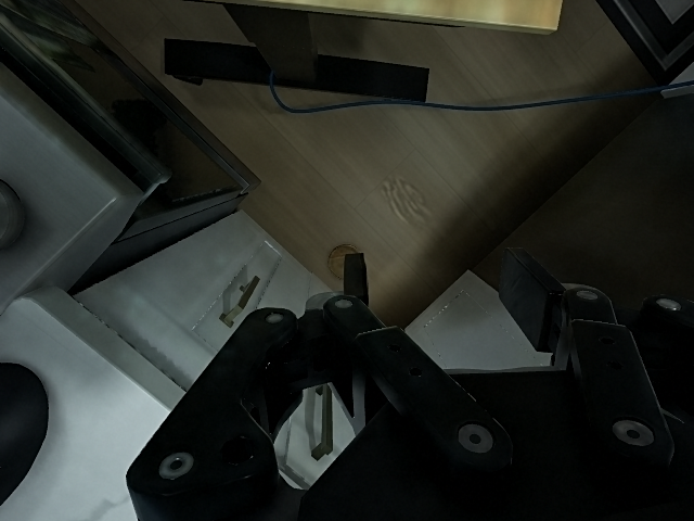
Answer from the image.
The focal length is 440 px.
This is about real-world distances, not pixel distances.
spatial distance pixel (421, 272) to pixel (471, 51) ... 59.5 centimetres
pixel (567, 123) camera depth ... 117.6 centimetres
closer one (pixel (196, 452), pixel (471, 51)) ... pixel (196, 452)
shallower of pixel (181, 195) and pixel (606, 206) ... pixel (181, 195)
sensor-to-pixel (421, 272) distance ... 124.7 centimetres
pixel (214, 135) distance from lens ... 111.6 centimetres
